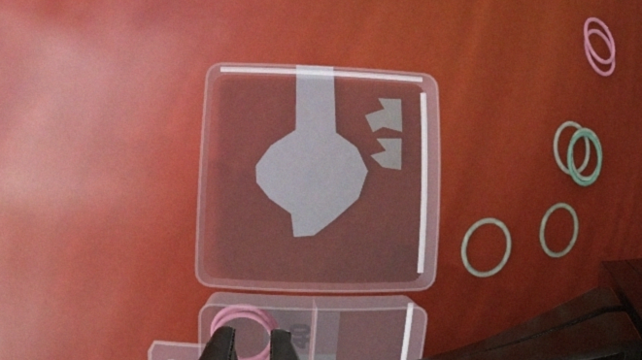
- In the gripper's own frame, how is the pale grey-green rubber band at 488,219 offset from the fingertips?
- 0.077 metres to the right, 0.015 metres up, 0.033 metres forward
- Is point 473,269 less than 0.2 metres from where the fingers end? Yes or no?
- yes
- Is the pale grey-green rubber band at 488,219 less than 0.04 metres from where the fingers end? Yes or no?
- no
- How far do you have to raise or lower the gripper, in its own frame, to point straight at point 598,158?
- 0.034 metres up
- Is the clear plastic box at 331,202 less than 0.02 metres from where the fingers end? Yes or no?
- no
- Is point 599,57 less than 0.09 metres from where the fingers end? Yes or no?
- no
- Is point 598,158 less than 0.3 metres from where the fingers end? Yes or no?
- yes
